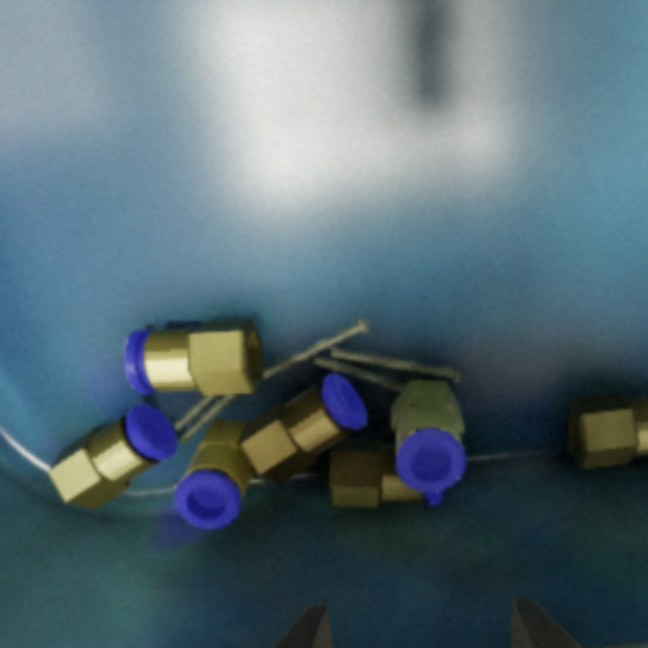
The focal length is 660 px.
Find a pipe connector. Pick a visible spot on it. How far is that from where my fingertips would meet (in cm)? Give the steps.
Where the fingertips would meet: at (421, 629), depth ≈ 11.3 cm
Pipe connector: at (416, 412), depth ≈ 15.3 cm
Ahead = object depth − fingertip depth = 15.3 − 11.3 = 4.0 cm
Right of the fingertips ≈ 0.0 cm
Down from the fingertips ≈ -3.8 cm
Total distance = √(ahead² + right² + down²) = √(4.0² + 0.0² + (-3.8)²) = 5.5 cm
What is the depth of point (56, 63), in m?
0.139
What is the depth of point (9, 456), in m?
0.181
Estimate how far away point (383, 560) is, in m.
0.160
